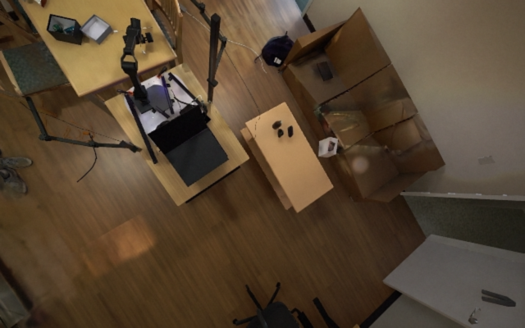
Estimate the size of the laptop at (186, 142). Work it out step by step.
Actual size ≈ 46.6 cm
Edges: (172, 118), (205, 175)
Size in the image = sqrt((205 - 172)^2 + (175 - 118)^2) = 66 px
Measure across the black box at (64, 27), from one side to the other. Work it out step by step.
Actual size ≈ 16.2 cm
Edges: (62, 41), (67, 18)
Size in the image = sqrt((67 - 62)^2 + (41 - 18)^2) = 24 px
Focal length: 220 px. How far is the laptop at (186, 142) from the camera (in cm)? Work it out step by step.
Distance = focal length * actual size / size in the image = 220 * 46.6 / 66 = 155.3 cm
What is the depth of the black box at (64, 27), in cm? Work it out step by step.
Distance = focal length * actual size / size in the image = 220 * 16.2 / 24 = 148.5 cm
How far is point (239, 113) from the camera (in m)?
2.684
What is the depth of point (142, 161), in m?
2.364
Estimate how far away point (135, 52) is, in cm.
172.1
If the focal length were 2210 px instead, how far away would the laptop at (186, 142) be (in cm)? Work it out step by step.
Distance = focal length * actual size / size in the image = 2210 * 46.6 / 66 = 1560.4 cm
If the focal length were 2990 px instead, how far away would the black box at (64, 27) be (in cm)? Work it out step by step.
Distance = focal length * actual size / size in the image = 2990 * 16.2 / 24 = 2018.2 cm
